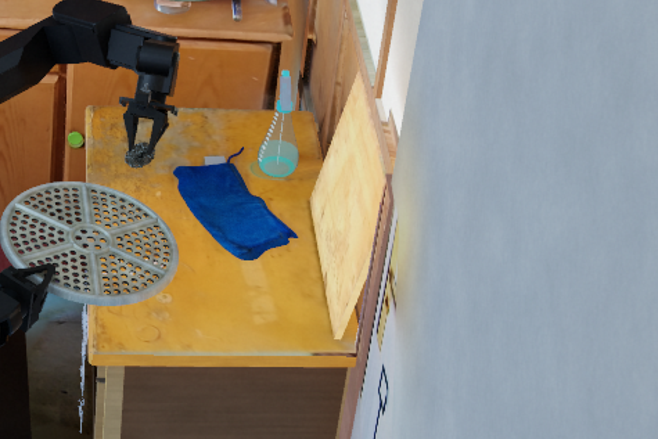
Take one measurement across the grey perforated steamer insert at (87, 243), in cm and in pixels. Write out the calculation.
True size: about 30.6 cm
Edge pixels: (2, 215), (175, 272)
Size in the image = sqrt((175 - 2)^2 + (272 - 215)^2) = 182 px
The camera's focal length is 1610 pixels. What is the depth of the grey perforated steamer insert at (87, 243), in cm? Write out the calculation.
Depth = focal length * true size / size in the image = 1610 * 30.6 / 182 = 270.7 cm
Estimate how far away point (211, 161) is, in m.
3.122
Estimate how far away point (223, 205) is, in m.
3.004
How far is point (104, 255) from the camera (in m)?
2.695
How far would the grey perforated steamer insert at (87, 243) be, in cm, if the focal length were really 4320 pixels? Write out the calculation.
Depth = focal length * true size / size in the image = 4320 * 30.6 / 182 = 726.3 cm
